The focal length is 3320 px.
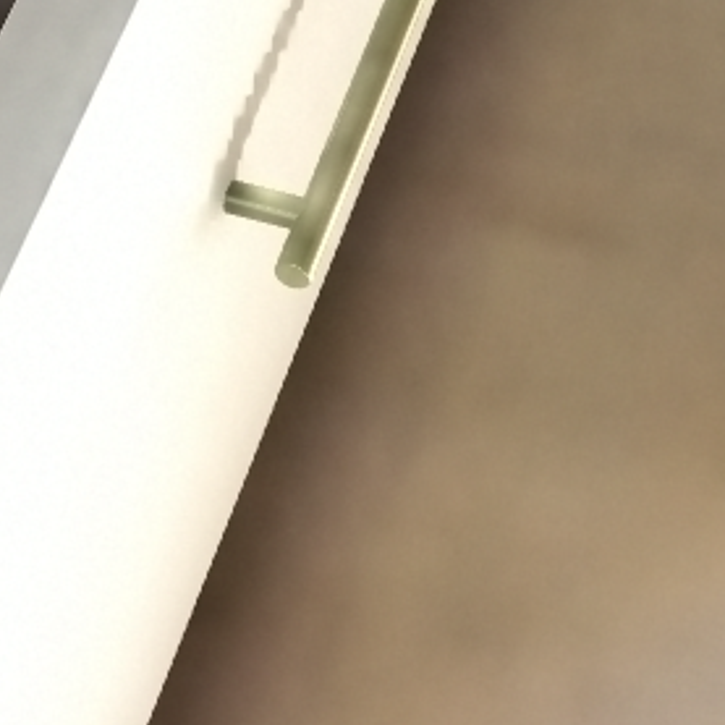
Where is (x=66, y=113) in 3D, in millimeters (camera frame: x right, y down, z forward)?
(-58, -49, 653)

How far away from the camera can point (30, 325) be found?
2.142 ft

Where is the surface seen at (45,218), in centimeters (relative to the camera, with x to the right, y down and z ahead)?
(-6.2, -2.8, 64.4)

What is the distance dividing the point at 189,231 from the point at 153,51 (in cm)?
8.2

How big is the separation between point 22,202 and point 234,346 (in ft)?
0.698

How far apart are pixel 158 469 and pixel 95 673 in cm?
5.1

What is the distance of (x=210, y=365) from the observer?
82.6 cm

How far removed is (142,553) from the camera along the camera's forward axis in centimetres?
80.4

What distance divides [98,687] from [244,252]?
11.7cm

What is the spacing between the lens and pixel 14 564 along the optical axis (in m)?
0.688

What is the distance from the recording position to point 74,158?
65.4 cm

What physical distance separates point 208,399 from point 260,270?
0.138 ft

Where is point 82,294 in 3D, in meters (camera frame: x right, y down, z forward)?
(-0.058, -0.014, 0.686)

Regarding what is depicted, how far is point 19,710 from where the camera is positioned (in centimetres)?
72.4

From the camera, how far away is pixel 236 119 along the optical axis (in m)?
0.785

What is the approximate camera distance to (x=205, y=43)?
73.6 centimetres

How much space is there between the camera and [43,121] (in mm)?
652
